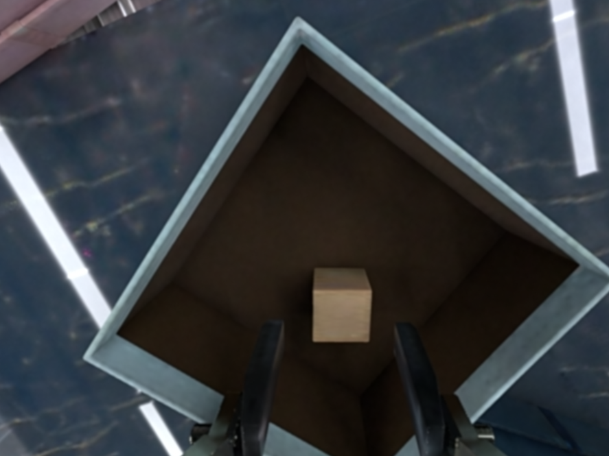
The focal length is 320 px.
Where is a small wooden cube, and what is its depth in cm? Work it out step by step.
Location: (336, 302)
Endpoints: (342, 268), (342, 341)
Size in pixels = 341 - 268 = 73 px
True size ≈ 4.0 cm
Depth = focal length * true size / size in pixels = 320 * 4.0 / 73 = 17.5 cm
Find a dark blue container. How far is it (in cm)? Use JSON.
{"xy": [564, 435], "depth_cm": 19.6}
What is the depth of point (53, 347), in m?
0.210
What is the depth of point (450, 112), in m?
0.174
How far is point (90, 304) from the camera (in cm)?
20.2
